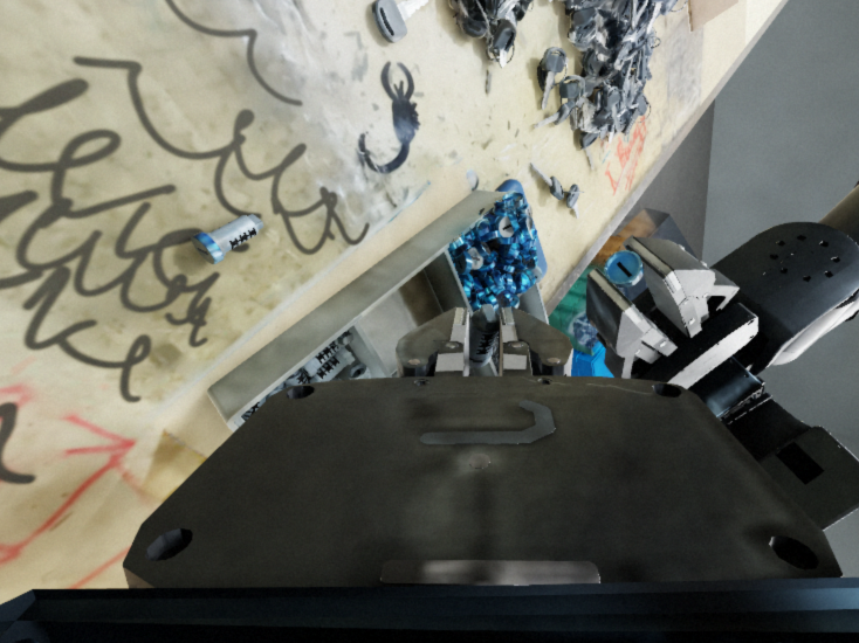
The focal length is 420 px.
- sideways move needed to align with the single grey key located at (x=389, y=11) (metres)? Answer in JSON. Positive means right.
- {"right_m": -0.060}
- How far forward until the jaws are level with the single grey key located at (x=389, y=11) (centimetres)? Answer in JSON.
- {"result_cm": 14.2}
